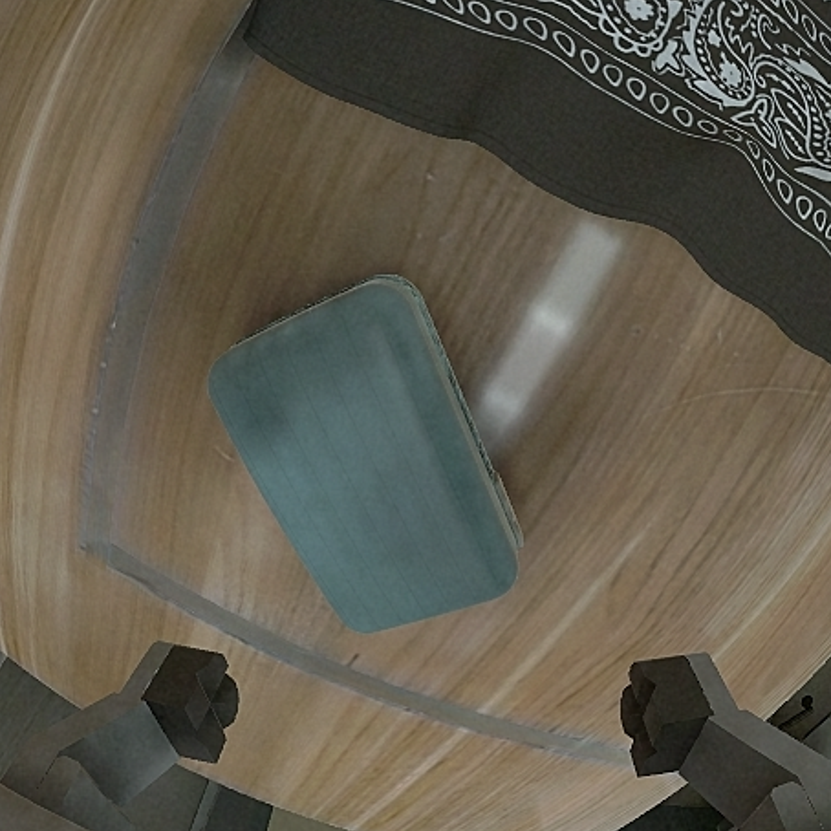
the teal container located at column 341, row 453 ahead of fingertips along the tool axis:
71 mm.
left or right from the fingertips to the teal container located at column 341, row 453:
Left.
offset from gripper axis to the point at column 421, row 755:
Left 19 mm, down 220 mm.
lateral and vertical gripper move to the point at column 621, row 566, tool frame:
Right 83 mm, down 62 mm.
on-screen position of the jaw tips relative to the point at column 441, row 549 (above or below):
Below.
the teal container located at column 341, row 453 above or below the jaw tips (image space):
Above.
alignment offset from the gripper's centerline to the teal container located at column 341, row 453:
Left 29 mm, up 18 mm.
